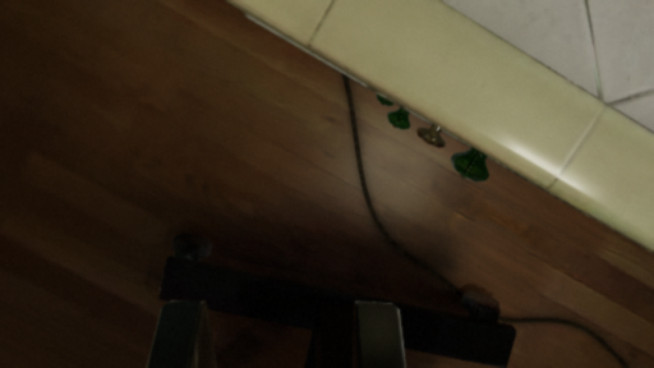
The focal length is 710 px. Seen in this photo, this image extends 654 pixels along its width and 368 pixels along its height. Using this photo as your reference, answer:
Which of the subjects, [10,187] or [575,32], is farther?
[10,187]

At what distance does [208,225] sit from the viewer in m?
1.330

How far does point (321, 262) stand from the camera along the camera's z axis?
135.2cm

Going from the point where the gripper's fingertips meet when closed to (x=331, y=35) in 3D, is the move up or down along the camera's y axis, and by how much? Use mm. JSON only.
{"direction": "up", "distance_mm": 103}

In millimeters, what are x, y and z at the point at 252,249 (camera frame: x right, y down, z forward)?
(-141, 124, 1343)

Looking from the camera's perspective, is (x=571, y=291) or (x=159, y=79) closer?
(x=159, y=79)

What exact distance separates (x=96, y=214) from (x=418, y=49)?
3.498 ft

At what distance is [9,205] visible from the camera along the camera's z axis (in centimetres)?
131.0

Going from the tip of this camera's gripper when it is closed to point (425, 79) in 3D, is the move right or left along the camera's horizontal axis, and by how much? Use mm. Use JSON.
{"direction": "right", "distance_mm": 59}

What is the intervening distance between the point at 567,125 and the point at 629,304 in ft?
3.741

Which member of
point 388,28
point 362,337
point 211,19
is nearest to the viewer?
point 362,337

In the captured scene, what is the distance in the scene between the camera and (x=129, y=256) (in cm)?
133.7

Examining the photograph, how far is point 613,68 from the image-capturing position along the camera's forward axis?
1.261ft

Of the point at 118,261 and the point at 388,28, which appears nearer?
the point at 388,28

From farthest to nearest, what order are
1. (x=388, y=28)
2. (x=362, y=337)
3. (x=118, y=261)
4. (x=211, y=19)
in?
(x=118, y=261) → (x=211, y=19) → (x=388, y=28) → (x=362, y=337)

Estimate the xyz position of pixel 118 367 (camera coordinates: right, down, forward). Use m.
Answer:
(-0.407, 0.357, 1.383)

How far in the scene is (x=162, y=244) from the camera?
1.335 meters

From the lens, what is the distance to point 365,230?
1.342 metres

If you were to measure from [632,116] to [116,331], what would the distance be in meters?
1.177

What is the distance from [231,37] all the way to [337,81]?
0.668 feet

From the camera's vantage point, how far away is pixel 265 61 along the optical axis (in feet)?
4.170

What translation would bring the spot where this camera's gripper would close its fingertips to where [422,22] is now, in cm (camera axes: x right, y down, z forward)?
(5.7, -11.0, 25.3)

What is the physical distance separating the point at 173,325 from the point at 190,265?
1139 mm

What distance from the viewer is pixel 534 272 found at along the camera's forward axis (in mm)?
1371

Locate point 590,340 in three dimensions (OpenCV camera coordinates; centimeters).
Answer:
(52.1, 30.9, 140.4)

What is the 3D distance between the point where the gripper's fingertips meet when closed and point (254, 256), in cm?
124.1

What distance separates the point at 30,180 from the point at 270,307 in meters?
0.501
